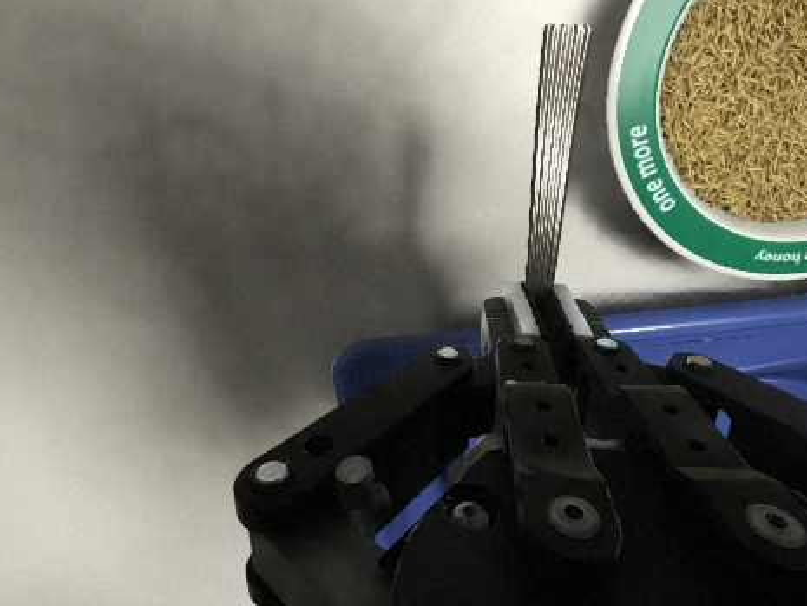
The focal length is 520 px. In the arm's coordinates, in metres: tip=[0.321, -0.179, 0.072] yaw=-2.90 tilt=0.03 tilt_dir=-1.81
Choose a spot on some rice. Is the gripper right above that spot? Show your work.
Rice: at (724, 32)
Where the gripper would land: (492, 218)
Offset right in the picture ≈ 0.084 m
Offset up in the picture ≈ 0.089 m
Picture right, in the arm's axes = (cos(yaw), sin(yaw)) = (cos(-2.90), sin(-2.90)) = (-0.971, -0.239)
Picture up, in the arm's axes = (-sin(yaw), cos(yaw)) = (0.239, -0.971)
Move = offset right · picture right + offset up · picture up = 0.084 · (-0.971, -0.239) + 0.089 · (0.239, -0.971) = (-0.060, -0.106) m
New position = tip + move = (0.321, -0.179) + (-0.060, -0.106) = (0.261, -0.285) m
Distance to move = √((-0.060)² + (-0.106)²) = 0.122 m
Lined up (within 0.02 m)? 0.122 ≥ 0.02, so no
